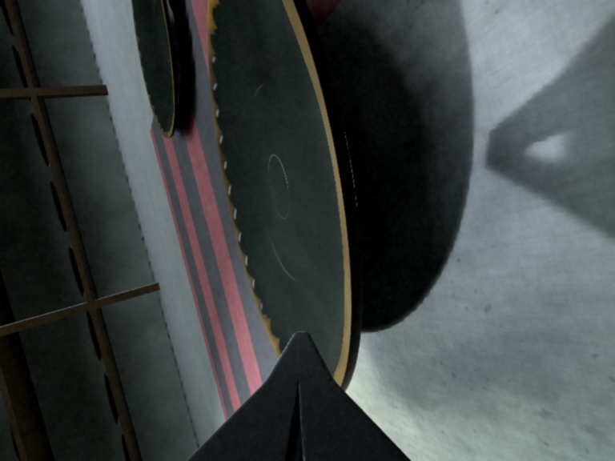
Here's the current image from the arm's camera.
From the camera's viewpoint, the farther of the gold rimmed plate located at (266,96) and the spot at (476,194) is the gold rimmed plate located at (266,96).
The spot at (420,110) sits 0.188 metres from the camera.
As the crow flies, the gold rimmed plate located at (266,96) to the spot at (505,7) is 0.152 metres.
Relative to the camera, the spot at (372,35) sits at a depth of 0.207 metres.
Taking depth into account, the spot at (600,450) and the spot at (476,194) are 0.118 metres apart.
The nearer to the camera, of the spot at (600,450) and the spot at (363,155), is the spot at (600,450).
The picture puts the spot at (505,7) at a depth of 0.142 metres.
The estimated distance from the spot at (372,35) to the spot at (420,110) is 0.057 metres.
